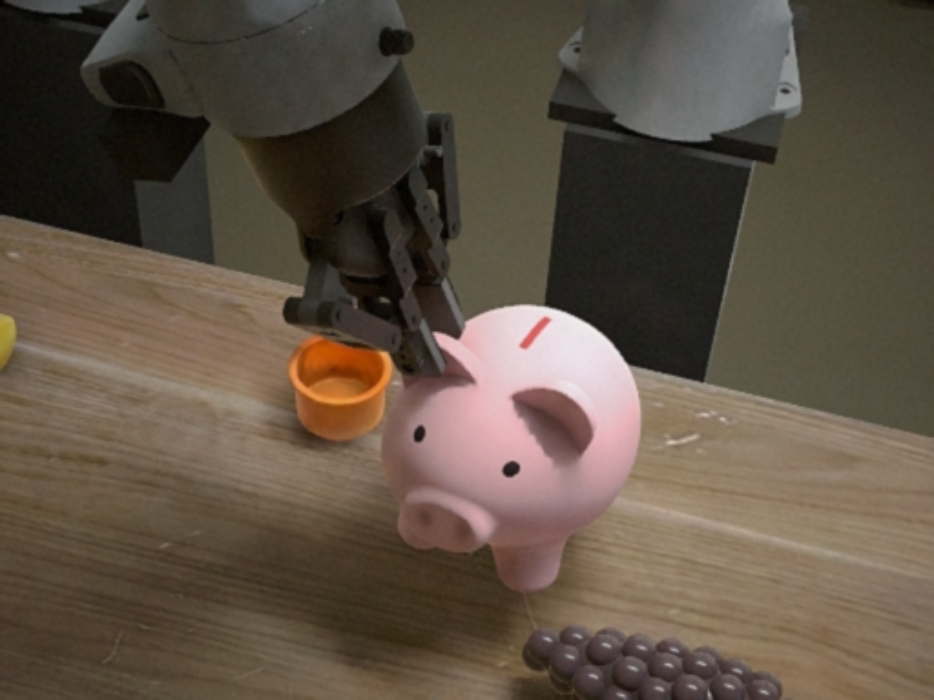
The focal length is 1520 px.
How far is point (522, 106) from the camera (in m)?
2.656
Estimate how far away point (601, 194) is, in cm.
115.8
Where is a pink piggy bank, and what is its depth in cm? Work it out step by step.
Pixel: (542, 469)
Edges: (460, 552), (564, 311)
Apparent span = sqrt((564 - 460)**2 + (552 - 311)**2) = 262 px
Real span ~ 13.3 cm
Depth = focal length * real span / apparent span = 1520 * 13.3 / 262 = 77.2 cm
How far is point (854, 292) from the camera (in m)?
2.342
